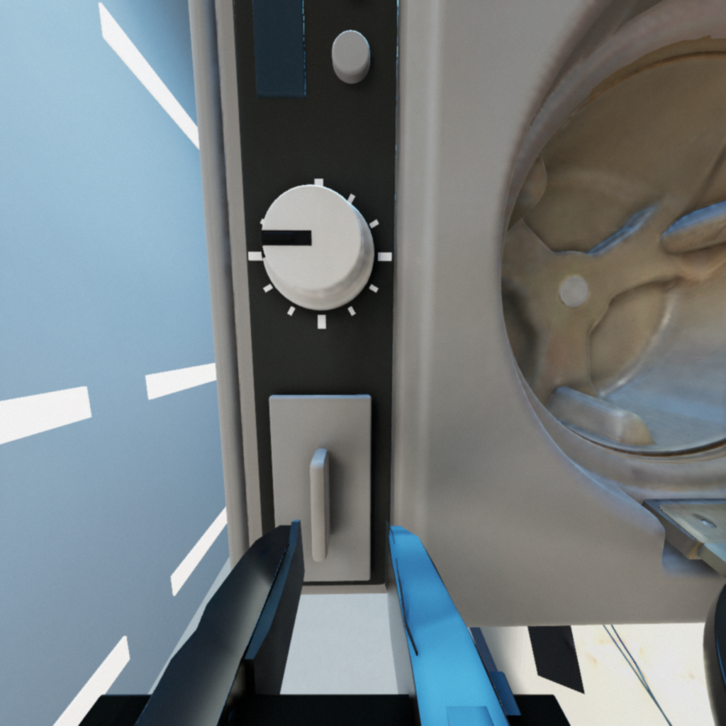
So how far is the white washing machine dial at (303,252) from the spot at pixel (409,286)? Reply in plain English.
Estimated: 49 millimetres.
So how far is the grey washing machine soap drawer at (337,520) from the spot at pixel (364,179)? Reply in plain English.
Estimated: 166 millimetres.
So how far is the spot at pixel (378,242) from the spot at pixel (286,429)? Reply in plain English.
Estimated: 100 millimetres.
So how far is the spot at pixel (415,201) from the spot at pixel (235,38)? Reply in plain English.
Estimated: 102 millimetres.
